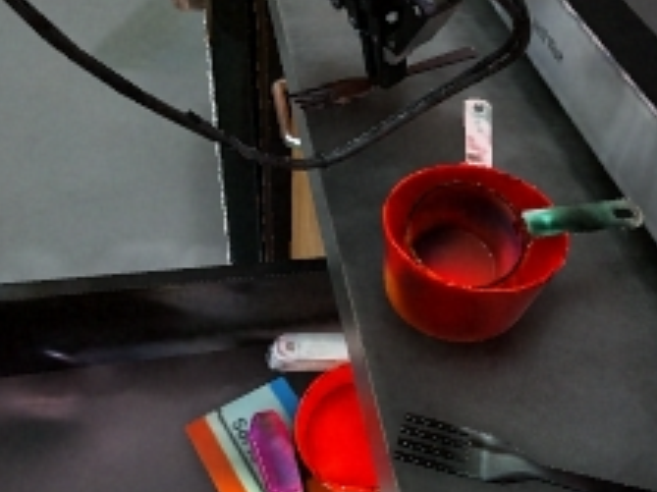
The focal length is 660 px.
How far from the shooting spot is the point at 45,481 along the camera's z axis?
0.418 metres

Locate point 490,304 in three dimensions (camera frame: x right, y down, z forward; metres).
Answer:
(0.072, 0.026, 0.285)

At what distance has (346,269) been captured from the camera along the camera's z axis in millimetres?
354

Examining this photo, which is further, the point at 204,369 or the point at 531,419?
the point at 204,369

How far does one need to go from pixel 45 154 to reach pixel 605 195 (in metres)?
1.572

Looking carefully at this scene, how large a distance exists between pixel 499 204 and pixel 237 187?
63.5 centimetres

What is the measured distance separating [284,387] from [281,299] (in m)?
0.058

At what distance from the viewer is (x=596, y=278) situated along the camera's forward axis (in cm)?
35.7

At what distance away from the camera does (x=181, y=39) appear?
7.079ft

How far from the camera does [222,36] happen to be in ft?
2.500

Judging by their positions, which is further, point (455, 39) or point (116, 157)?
point (116, 157)

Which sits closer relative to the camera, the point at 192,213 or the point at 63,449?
the point at 63,449

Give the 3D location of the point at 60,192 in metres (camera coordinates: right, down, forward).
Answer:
(-0.578, -0.117, 1.646)

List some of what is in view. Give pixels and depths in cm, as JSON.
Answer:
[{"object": "purple clip", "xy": [281, 481], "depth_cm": 37.8}, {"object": "small red measuring cup", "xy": [458, 251], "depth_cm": 33.7}]

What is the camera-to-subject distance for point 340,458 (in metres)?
0.403

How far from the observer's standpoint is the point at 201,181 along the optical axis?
1702 millimetres

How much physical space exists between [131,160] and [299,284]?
138.4 centimetres

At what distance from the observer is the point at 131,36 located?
2145mm
